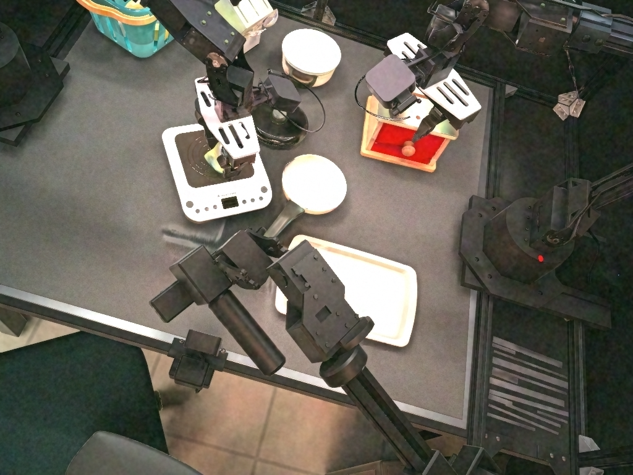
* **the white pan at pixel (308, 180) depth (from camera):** 0.915 metres
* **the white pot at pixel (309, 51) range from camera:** 1.055 metres
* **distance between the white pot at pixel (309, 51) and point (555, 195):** 0.563 metres
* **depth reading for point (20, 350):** 0.899 metres
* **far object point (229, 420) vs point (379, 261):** point (229, 420)
